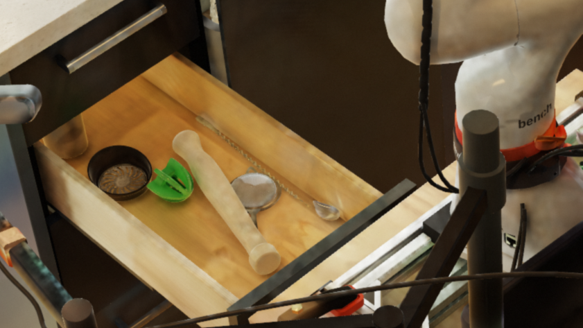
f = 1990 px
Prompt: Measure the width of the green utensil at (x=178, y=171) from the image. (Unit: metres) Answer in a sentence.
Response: It measures about 0.06 meters.

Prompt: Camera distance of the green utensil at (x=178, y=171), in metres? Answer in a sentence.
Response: The green utensil at (x=178, y=171) sits about 2.75 meters away.

